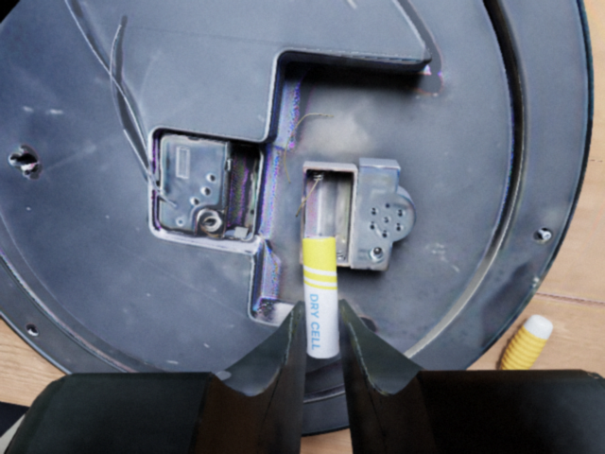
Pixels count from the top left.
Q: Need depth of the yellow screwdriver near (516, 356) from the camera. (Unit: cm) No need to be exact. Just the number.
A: 25
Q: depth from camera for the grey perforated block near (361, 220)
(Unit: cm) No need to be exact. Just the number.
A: 19
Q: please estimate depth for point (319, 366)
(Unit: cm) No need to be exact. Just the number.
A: 22
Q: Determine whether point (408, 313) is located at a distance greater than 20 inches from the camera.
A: no
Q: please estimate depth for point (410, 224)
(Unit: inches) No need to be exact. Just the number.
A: 7
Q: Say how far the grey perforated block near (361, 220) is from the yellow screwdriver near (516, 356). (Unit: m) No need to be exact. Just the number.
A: 0.16
